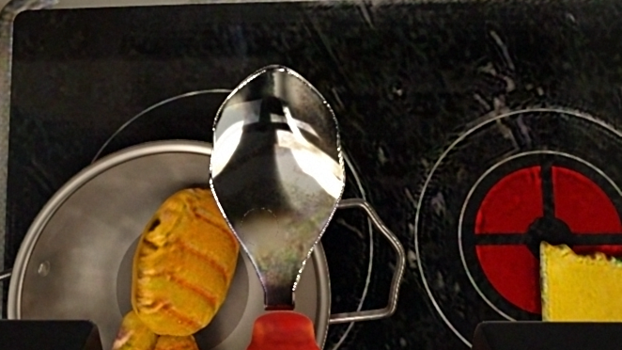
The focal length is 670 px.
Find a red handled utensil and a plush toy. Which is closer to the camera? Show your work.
Red handled utensil: pixel (285, 169), depth ≈ 15.9 cm
Plush toy: pixel (168, 283), depth ≈ 21.0 cm
Comparison: 15.9 < 21.0
Closer to the camera: red handled utensil
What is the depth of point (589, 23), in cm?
23.9
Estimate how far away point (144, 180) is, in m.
0.227
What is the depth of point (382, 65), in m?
0.240
